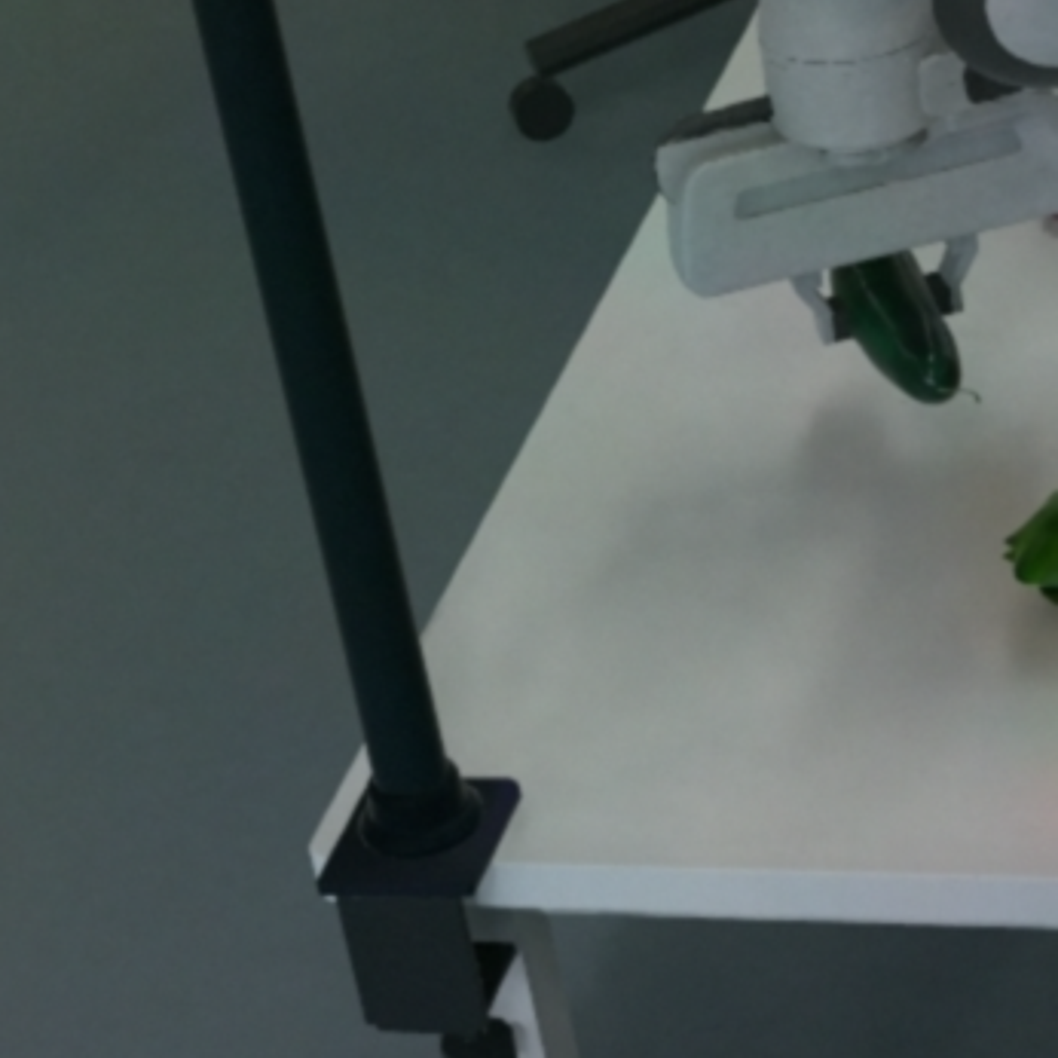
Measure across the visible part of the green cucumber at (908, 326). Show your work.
Physical size ≈ 4.2 cm
Edge pixels: (861, 348), (941, 312)
Size in the image = √((941 − 861)² + (348 − 312)²) = 88 px
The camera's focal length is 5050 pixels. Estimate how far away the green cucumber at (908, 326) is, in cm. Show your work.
Depth = focal length × physical size ÷ size in the image = 5050 × 4.2 ÷ 88 = 241.0 cm
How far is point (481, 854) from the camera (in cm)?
228.2
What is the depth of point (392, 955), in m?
2.300
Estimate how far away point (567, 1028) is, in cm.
242.5
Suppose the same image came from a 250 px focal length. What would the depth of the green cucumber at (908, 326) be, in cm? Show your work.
Depth = focal length × physical size ÷ size in the image = 250 × 4.2 ÷ 88 = 11.9 cm
